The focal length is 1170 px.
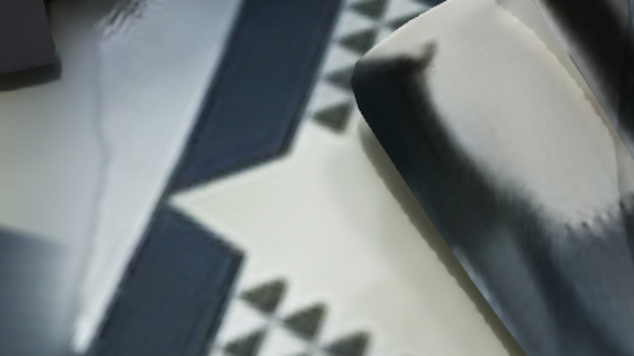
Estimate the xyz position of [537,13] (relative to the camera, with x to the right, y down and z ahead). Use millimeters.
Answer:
(69, -51, 361)

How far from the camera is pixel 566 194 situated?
12.81 inches

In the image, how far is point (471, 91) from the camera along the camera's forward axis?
352 mm

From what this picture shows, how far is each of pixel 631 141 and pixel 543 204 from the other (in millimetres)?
30

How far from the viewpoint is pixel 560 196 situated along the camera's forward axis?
0.33 metres

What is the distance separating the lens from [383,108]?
373mm

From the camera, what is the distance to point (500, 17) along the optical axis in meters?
0.37

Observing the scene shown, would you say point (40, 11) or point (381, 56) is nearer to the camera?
point (381, 56)

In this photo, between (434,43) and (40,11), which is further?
(40,11)

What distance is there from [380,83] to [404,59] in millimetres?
11

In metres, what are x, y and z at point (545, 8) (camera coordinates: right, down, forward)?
(0.067, -0.050, 0.340)

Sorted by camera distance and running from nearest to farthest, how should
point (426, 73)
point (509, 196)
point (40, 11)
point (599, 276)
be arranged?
point (599, 276), point (509, 196), point (426, 73), point (40, 11)

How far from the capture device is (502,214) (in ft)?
1.11

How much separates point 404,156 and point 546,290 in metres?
0.07

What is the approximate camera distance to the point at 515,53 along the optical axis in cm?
34.9

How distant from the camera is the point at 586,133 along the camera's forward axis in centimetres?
32.9

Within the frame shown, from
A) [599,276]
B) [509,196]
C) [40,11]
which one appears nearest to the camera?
[599,276]

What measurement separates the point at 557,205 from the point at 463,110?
44 millimetres

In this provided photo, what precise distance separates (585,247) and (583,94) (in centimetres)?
4.7

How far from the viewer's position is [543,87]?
34.0 cm

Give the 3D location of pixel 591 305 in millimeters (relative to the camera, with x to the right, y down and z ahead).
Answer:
(74, 34, 314)

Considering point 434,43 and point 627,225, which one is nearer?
point 627,225

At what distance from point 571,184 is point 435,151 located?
1.88 inches
